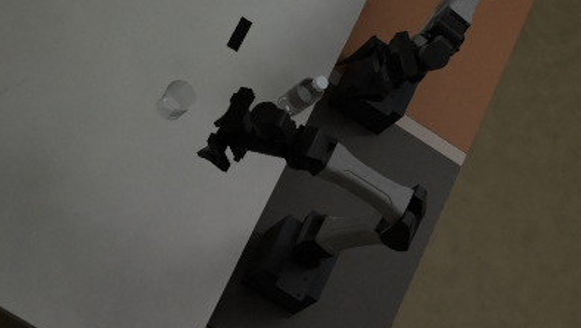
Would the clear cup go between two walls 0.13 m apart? Yes.
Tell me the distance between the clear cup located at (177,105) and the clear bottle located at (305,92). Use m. About 0.28 m.
